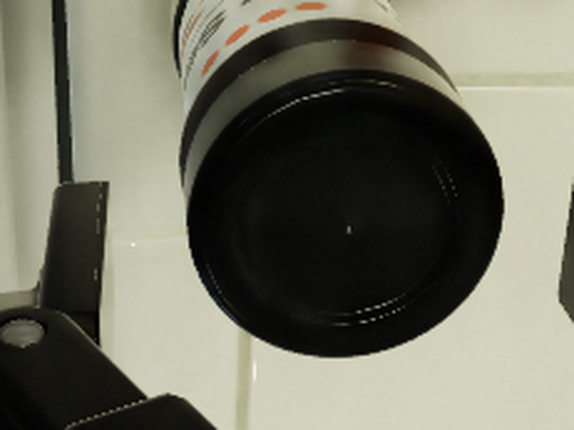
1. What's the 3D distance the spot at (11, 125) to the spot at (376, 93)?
9.4in
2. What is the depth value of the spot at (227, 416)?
12.1in
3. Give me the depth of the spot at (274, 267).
6.7in
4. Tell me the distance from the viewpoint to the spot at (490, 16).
10.6in
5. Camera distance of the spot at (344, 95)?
6.3in
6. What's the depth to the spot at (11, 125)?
14.9in
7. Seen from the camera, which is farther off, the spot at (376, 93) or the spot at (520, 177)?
the spot at (520, 177)
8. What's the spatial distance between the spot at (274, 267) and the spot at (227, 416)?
5.7in
